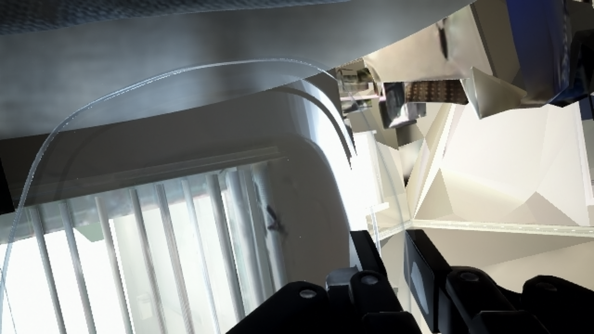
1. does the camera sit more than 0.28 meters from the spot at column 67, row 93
Yes
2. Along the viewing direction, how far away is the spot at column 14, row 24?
0.208 meters
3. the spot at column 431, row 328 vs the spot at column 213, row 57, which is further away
The spot at column 213, row 57
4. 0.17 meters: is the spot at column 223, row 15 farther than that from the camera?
Yes
